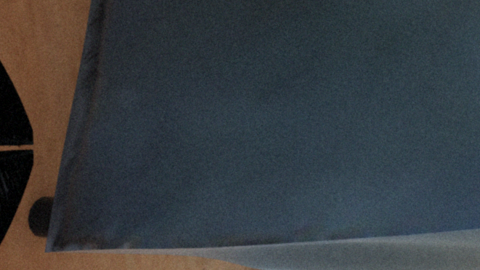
I want to know the distance between the gripper fingertips and the surface at (423,265). Measure in centimeters. Number only.
22.3
What's the approach distance from the fingertips to the surface at (117,245)? Measure in centimeters. Number only.
3.1
What horizontal-and-vertical displacement aligns the gripper with the surface at (117,245)? Measure in centimeters. Number only. Positive means left and down.
(-2.7, +4.2)
